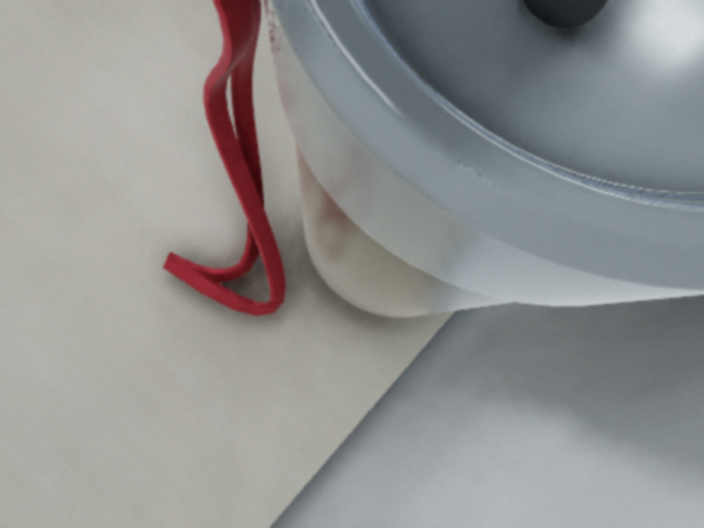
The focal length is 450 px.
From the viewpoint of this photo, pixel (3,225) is 16.9 centimetres away.
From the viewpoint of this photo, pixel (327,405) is 17.1 centimetres away.
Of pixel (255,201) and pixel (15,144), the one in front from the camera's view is pixel (255,201).
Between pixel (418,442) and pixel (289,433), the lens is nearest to pixel (418,442).
